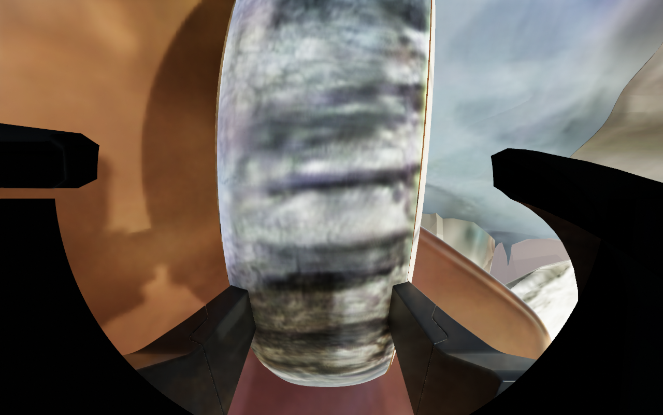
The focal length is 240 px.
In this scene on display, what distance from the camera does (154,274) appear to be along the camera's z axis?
19.9 centimetres

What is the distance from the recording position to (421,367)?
77mm

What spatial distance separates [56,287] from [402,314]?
0.09 metres

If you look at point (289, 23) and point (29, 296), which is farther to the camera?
point (289, 23)

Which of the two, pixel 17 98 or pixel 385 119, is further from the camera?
pixel 17 98

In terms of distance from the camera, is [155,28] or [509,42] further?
[509,42]

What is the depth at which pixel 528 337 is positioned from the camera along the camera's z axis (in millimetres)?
393

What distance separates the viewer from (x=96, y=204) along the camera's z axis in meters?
0.15

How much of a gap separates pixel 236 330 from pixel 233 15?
11.2 cm

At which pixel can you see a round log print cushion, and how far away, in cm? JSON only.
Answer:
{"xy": [312, 271], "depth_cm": 9.0}

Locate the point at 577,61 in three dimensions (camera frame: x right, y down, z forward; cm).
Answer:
(48.2, -28.5, 48.0)

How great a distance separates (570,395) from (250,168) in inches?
3.21

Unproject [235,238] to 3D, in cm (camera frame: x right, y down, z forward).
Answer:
(-3.5, 1.1, 8.8)

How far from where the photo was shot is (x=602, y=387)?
0.49 inches

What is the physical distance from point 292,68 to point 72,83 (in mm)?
137

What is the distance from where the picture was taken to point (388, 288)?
0.10m

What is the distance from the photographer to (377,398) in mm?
310

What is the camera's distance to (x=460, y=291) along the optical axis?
41.6 centimetres
